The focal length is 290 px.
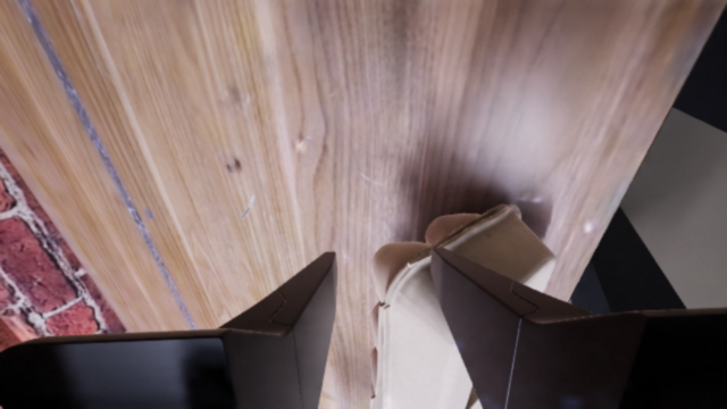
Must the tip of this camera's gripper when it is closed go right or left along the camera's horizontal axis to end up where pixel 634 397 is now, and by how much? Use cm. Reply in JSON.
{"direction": "right", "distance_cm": 2.8}

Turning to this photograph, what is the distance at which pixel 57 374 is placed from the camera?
0.035 meters

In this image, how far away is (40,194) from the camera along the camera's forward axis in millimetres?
463

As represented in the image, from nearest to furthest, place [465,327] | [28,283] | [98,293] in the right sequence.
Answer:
[465,327] < [28,283] < [98,293]

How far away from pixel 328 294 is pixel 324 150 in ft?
0.482

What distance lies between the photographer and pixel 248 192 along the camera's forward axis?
0.272 metres

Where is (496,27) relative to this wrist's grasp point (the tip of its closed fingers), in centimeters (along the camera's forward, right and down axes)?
(3.3, 5.8, -10.9)

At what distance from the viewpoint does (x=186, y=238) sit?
35.6cm

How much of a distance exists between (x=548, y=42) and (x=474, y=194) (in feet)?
0.291

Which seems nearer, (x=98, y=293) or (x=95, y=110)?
(x=95, y=110)

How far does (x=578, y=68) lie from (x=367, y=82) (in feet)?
0.357

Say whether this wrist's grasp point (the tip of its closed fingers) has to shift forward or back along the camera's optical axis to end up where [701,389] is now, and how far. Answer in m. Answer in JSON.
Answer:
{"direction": "back", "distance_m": 0.074}

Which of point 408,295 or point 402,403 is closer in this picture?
point 408,295

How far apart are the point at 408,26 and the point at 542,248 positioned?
0.138m

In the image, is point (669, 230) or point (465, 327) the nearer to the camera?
point (465, 327)

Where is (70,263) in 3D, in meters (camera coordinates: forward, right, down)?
(0.543, -0.547, 0.109)

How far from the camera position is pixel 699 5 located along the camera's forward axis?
0.115 m

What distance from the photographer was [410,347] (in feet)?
0.445

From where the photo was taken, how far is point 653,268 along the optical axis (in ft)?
2.201

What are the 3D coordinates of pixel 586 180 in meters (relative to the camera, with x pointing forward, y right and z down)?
(0.160, 0.123, -0.013)

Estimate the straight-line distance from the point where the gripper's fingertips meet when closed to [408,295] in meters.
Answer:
0.028

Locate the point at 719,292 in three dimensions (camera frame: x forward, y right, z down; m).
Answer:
(0.950, 1.166, 0.288)

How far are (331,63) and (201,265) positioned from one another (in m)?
0.318

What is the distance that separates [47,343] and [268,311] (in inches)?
1.34

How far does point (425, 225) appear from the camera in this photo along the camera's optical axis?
0.215 metres

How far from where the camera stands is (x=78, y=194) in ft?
1.346

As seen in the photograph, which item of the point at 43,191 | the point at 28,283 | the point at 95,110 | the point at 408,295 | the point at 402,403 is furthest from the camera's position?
the point at 28,283
